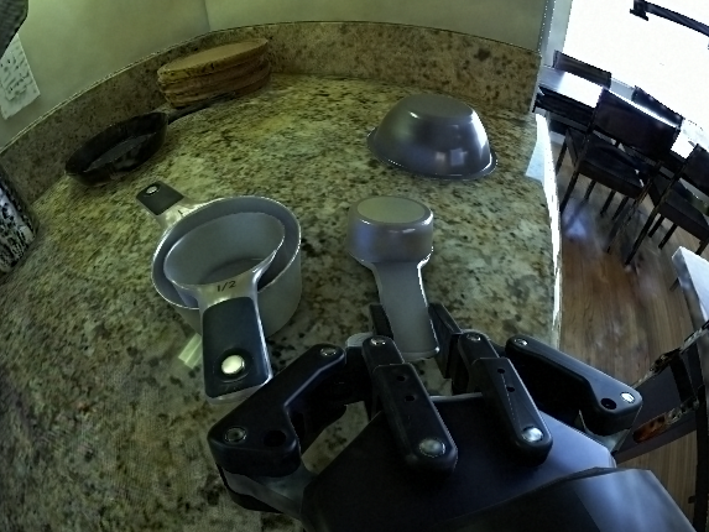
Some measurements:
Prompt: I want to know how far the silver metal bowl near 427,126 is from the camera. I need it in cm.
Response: I'd estimate 27.9 cm.

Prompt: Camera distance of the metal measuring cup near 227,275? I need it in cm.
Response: About 20.8 cm from the camera.

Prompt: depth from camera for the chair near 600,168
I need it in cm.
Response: Somewhere near 132.4 cm.

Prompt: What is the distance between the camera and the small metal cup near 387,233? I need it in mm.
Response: It's roughly 188 mm from the lens.

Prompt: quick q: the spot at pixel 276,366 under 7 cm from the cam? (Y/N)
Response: N

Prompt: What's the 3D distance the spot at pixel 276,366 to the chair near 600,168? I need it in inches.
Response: About 71.7 in, straight-line.

